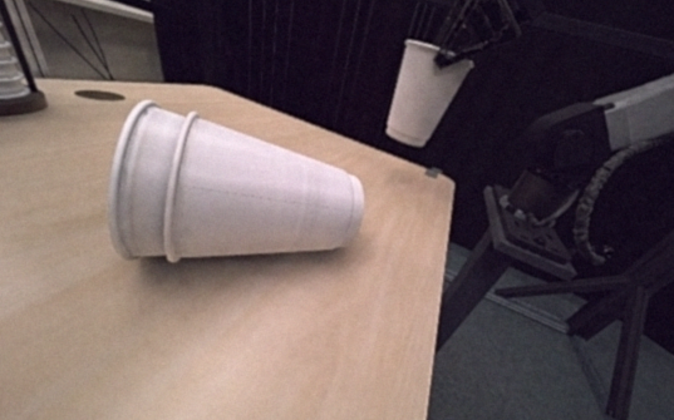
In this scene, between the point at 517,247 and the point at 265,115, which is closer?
the point at 517,247

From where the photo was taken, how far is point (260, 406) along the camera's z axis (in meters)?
0.10

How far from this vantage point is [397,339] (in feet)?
0.46

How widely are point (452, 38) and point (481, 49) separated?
3.3 centimetres

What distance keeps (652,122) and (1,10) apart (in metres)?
0.67

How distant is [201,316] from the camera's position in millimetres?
133

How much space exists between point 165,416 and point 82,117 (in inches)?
14.19

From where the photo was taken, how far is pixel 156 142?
117 mm

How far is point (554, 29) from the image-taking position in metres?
0.71

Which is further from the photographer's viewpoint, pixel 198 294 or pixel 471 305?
pixel 471 305

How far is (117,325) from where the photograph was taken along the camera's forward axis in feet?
0.41

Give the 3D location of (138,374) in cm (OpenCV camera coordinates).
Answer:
(-8.3, 7.0, 10.8)

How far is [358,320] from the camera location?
147mm

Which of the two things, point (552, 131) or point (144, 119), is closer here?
point (144, 119)

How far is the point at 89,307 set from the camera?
12.8cm

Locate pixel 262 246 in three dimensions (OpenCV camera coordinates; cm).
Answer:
(-4.3, 2.2, 15.0)
